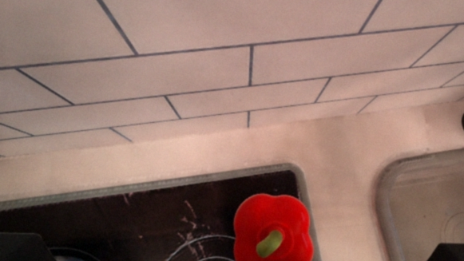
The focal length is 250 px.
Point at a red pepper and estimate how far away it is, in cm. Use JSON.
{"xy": [271, 242], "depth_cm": 11.8}
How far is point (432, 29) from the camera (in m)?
0.119
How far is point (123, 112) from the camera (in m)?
0.153
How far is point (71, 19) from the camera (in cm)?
8.3
